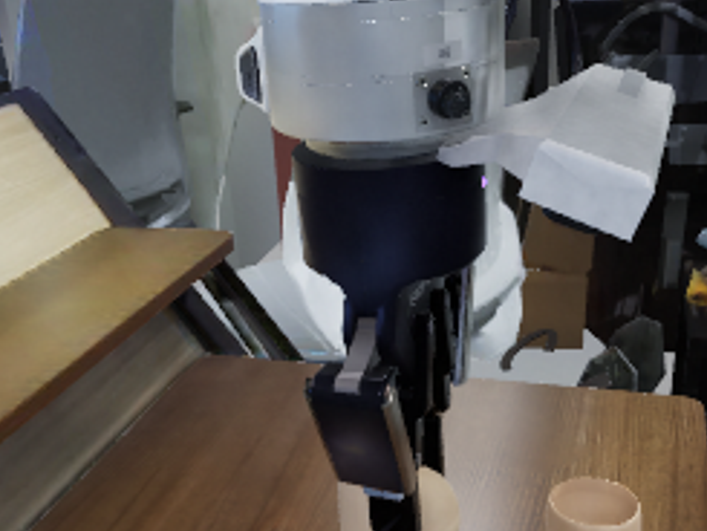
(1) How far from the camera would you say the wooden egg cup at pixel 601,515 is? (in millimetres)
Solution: 501 millimetres
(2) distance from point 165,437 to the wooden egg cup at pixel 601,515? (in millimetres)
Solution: 371 millimetres
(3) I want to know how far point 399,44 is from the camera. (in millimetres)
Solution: 303 millimetres
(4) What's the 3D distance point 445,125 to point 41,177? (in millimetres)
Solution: 627 millimetres
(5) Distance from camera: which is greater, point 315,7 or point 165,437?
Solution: point 165,437
